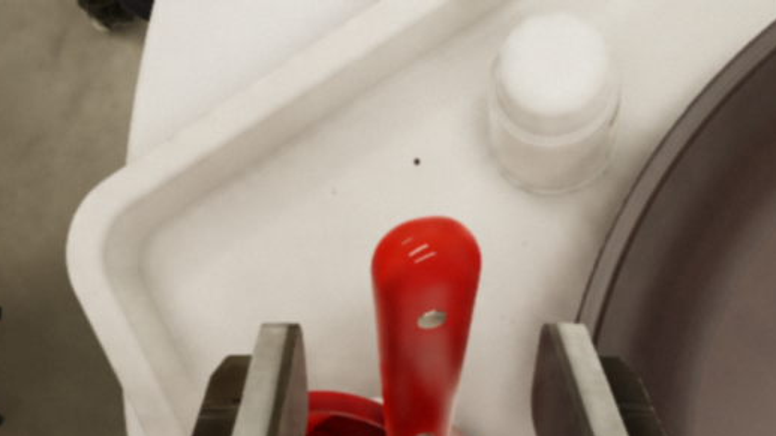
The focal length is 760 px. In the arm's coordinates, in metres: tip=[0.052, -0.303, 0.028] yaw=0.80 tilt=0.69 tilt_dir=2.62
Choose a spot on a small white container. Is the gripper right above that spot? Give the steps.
Small white container: pixel (562, 87)
Spot straight below the gripper: (436, 361)
Gap right in the picture: about 0.029 m
Gap up in the picture: about 0.071 m
Picture right, in the arm's axes = (cos(yaw), sin(yaw)) = (cos(0.80), sin(0.80)) = (0.697, 0.717)
Picture up, in the arm's axes = (-sin(yaw), cos(yaw)) = (-0.717, 0.697)
Move = gap right * picture right + gap up * picture up = 0.029 * (0.697, 0.717) + 0.071 * (-0.717, 0.697) = (-0.031, 0.070) m
Goal = tip + move = (0.052, -0.303) + (-0.031, 0.070) = (0.021, -0.233) m
Length of the move = sqrt((-0.031)^2 + 0.070^2) = 0.077 m
Lined up (within 0.02 m)? 0.077 >= 0.02, so no
